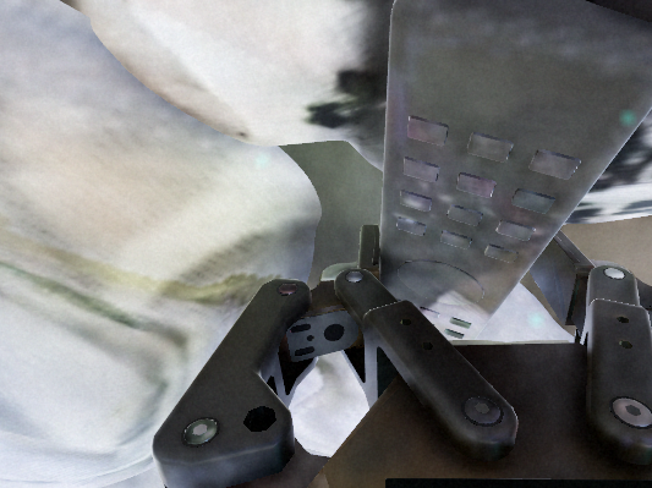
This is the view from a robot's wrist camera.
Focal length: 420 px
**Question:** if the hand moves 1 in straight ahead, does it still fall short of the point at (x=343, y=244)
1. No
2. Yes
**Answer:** 2. Yes

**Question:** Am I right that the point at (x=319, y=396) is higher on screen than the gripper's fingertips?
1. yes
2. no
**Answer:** 2. no

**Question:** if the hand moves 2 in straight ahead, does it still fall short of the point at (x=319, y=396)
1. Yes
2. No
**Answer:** 2. No

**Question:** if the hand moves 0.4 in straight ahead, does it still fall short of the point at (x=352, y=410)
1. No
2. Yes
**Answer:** 2. Yes

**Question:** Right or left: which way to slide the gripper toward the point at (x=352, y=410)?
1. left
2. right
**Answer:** 1. left

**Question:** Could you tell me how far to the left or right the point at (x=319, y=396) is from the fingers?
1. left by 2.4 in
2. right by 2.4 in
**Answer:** 1. left by 2.4 in

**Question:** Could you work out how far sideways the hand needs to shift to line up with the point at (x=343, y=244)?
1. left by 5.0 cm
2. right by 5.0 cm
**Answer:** 1. left by 5.0 cm

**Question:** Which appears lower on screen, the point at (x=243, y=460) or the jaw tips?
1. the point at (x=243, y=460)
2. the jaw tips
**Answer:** 1. the point at (x=243, y=460)

